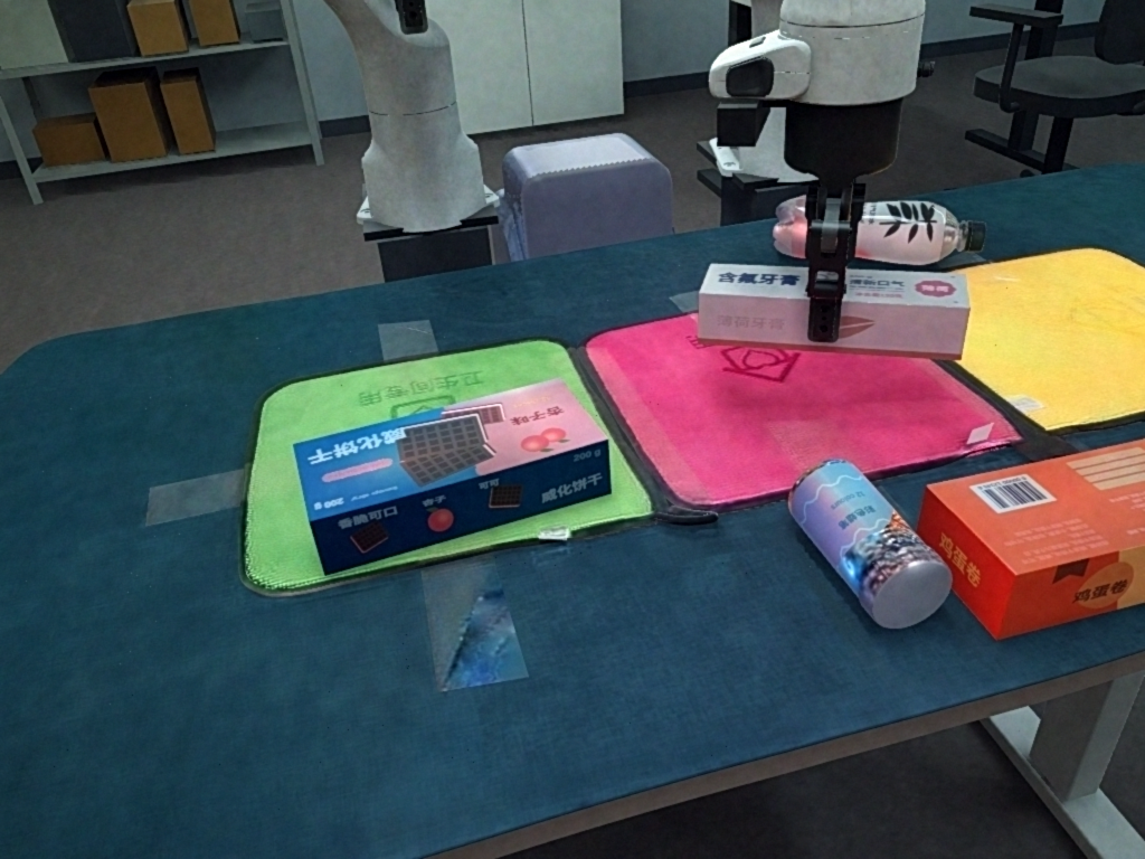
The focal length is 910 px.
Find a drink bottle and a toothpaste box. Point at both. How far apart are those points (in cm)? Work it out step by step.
Drink bottle: pixel (920, 243), depth ~ 93.5 cm
Toothpaste box: pixel (935, 303), depth ~ 63.6 cm
Gap across the image ~ 14.8 cm
Depth gap = 93.5 - 63.6 = 29.9 cm
Straight-line distance = sqrt(gap across the image**2 + depth gap**2) = sqrt(14.8**2 + 29.9**2) = 33.4 cm
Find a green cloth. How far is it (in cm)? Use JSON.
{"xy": [453, 603], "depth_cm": 58.5}
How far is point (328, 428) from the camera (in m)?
0.77
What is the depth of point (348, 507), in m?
0.59
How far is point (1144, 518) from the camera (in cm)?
53.4
